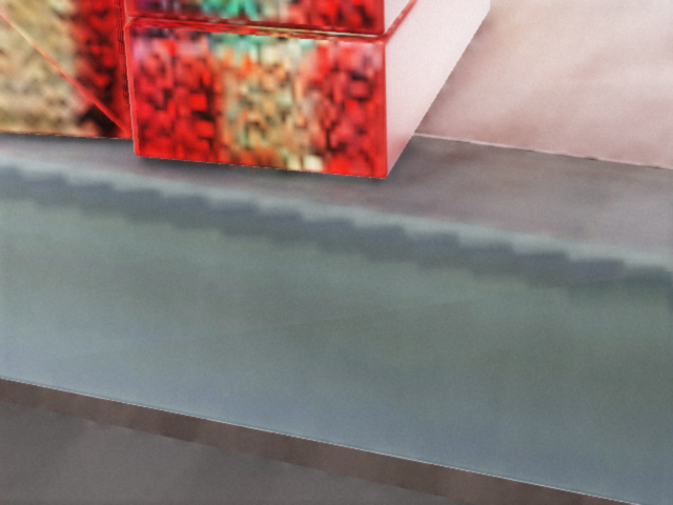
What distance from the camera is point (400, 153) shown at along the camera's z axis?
0.430 meters

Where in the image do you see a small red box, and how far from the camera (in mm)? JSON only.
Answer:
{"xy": [341, 103], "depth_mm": 414}

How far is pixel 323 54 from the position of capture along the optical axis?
1.345 ft

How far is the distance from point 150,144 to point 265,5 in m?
0.044

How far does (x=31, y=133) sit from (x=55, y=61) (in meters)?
0.020

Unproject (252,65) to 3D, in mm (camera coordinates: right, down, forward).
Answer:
(-18, -41, 416)

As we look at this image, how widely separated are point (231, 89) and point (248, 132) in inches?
0.41

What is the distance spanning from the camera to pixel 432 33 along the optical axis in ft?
1.476

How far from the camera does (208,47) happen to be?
0.417 metres

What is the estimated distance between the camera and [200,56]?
41.9cm

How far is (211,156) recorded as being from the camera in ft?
1.408

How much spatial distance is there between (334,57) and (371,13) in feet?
0.041

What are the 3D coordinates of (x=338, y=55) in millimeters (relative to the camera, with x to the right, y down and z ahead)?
(0, -43, 409)

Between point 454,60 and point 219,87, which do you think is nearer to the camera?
point 219,87

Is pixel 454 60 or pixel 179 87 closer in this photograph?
pixel 179 87

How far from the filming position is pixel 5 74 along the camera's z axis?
0.442m

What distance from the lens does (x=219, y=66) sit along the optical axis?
16.47 inches
